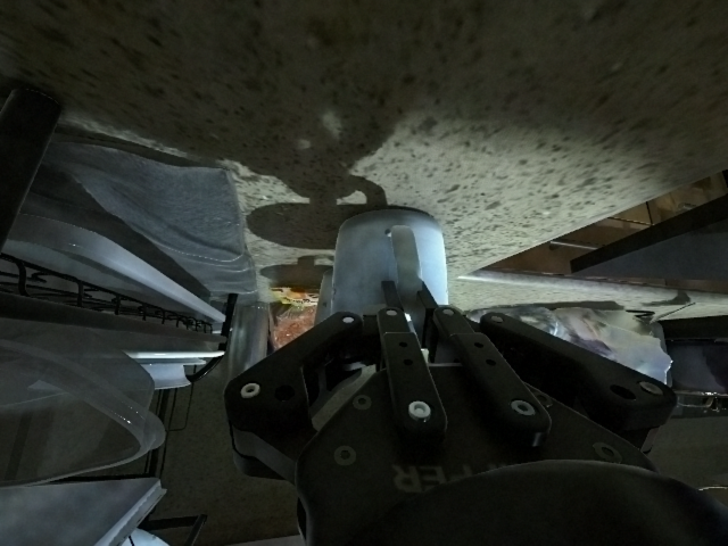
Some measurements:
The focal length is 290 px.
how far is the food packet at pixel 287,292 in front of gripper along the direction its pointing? Approx. 26.4 cm
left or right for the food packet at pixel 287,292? Left
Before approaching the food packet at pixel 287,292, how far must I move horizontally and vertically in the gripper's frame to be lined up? Left by 13.1 cm, down by 11.5 cm
